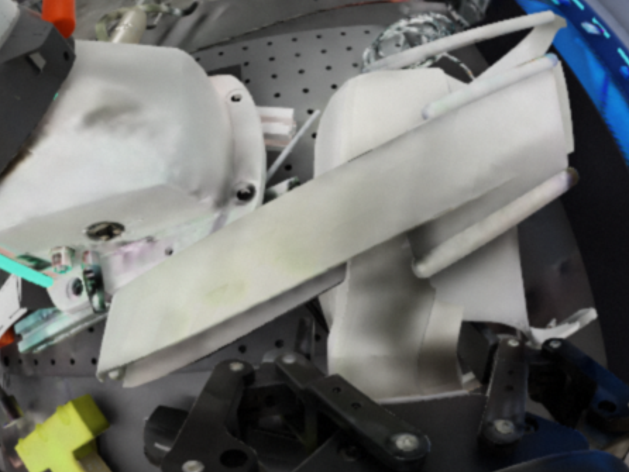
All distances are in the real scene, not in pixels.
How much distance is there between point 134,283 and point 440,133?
15.1cm

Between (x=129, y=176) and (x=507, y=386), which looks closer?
(x=507, y=386)

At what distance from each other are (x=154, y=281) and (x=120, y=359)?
3.8 cm

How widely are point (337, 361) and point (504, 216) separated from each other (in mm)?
90

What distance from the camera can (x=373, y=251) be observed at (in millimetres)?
130

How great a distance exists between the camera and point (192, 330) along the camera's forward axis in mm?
114

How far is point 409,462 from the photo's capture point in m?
0.059

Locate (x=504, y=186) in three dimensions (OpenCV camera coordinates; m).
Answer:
(0.085, -0.022, 0.130)

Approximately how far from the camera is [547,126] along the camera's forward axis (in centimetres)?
13.8

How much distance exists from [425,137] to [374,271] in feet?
0.205

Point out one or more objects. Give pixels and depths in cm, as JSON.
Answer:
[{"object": "yellow power outlet block", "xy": [83, 469], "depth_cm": 16.1}]

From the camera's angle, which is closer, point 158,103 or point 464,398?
point 464,398

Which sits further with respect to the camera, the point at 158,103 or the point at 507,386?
the point at 158,103

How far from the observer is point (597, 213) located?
200 millimetres

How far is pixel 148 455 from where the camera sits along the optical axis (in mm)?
164

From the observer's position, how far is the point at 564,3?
0.623 feet

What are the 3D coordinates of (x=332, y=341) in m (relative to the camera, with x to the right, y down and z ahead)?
(0.007, 0.041, 0.125)

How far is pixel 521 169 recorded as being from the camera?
13.2cm
